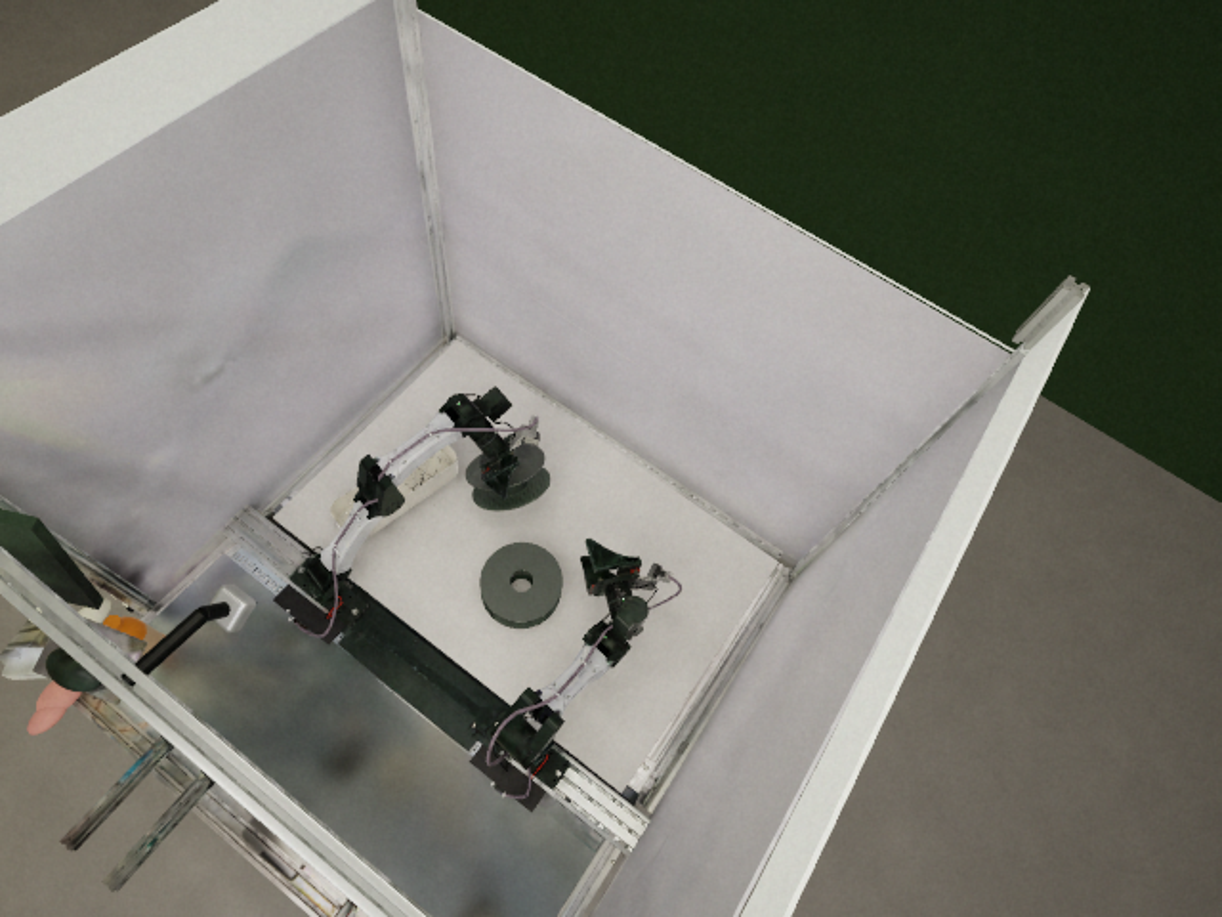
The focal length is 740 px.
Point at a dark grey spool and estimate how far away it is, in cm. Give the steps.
Location: (543, 577)
Opposite edges: (521, 542), (521, 628)
Size in the image = 628 − 542 = 86 px
Actual size ≈ 20.9 cm
Depth = focal length × actual size ÷ size in the image = 740 × 20.9 ÷ 86 = 179.8 cm
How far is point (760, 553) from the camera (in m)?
1.989
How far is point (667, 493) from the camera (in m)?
2.039
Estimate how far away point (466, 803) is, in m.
1.634
